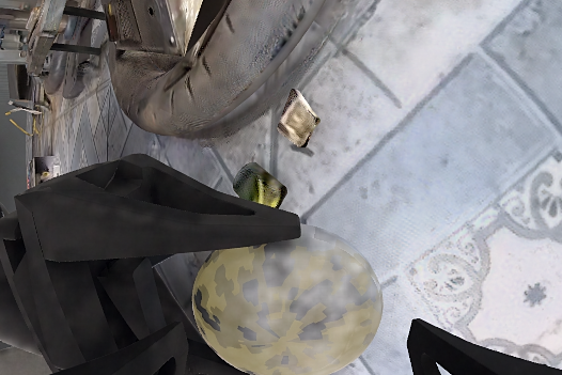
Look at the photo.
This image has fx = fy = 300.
range to the small beige block at (x=306, y=121) ... 26 cm
grip width for the small beige block at (x=306, y=121) ... 3 cm
the round cover camera distance ... 10 cm
